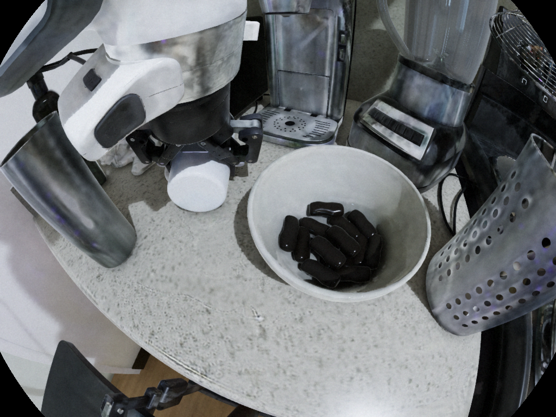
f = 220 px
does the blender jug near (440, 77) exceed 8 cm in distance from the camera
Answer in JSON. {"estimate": true}
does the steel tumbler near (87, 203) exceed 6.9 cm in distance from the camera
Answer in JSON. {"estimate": true}
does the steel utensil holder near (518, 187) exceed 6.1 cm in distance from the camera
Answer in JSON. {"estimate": true}
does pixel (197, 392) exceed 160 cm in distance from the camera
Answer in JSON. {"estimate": false}
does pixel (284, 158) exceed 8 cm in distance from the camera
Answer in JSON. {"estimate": true}
